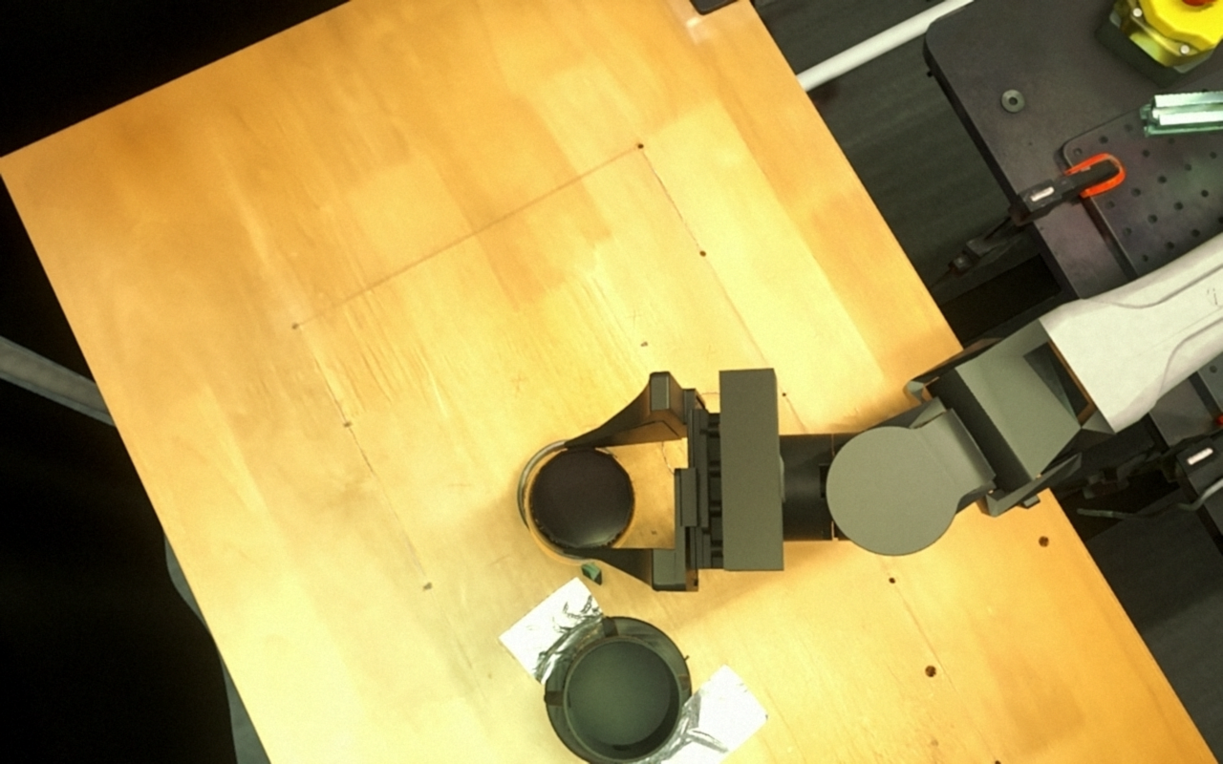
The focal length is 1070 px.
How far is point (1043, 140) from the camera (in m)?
0.890
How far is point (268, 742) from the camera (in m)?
0.751
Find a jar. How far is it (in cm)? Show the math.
Pixel: (563, 490)
Edges: (524, 506), (638, 506)
Apparent size = 638 − 524 = 114 px
Real size ≈ 6.9 cm
Distance = focal length × real size / apparent size = 1070 × 6.9 / 114 = 64.8 cm
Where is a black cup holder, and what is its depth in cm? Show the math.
Pixel: (626, 670)
Edges: (511, 627), (726, 756)
Apparent size = √((726 − 511)² + (756 − 627)²) = 251 px
Real size ≈ 17.8 cm
Distance = focal length × real size / apparent size = 1070 × 17.8 / 251 = 75.9 cm
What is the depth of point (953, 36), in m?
0.907
